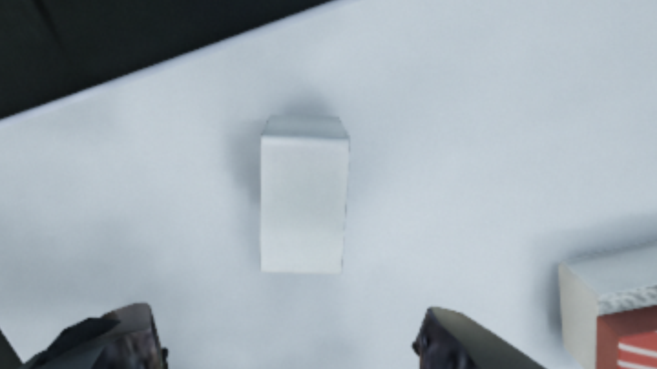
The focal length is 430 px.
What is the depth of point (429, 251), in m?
0.149
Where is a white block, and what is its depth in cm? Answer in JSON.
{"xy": [318, 200], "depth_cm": 10.2}
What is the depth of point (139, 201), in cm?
14.4
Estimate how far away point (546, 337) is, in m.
0.161
